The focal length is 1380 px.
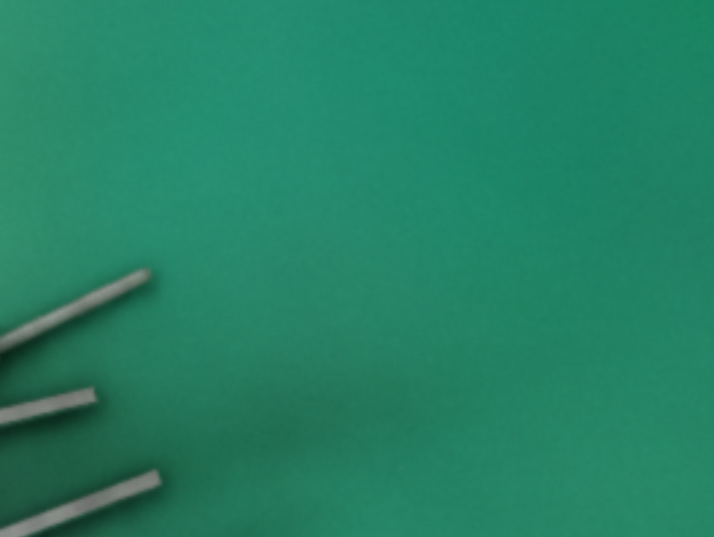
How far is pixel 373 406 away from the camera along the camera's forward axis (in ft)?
2.400

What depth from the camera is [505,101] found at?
2.602ft

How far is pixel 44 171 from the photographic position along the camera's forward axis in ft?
2.512

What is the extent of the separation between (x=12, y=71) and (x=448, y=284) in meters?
0.280

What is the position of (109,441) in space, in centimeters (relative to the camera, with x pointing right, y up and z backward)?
(-13.0, -9.0, -71.8)

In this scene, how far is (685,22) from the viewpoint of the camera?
81.5cm

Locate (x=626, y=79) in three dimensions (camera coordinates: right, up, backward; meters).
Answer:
(0.153, 0.108, -0.801)

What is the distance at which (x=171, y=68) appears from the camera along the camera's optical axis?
790mm

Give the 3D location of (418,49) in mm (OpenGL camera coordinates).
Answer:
(35, 126, -801)

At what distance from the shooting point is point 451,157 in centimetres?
78.0

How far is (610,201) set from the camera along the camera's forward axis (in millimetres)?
776

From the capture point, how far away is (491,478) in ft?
2.370

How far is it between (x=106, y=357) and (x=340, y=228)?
0.147m

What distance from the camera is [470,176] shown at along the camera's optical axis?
0.777m
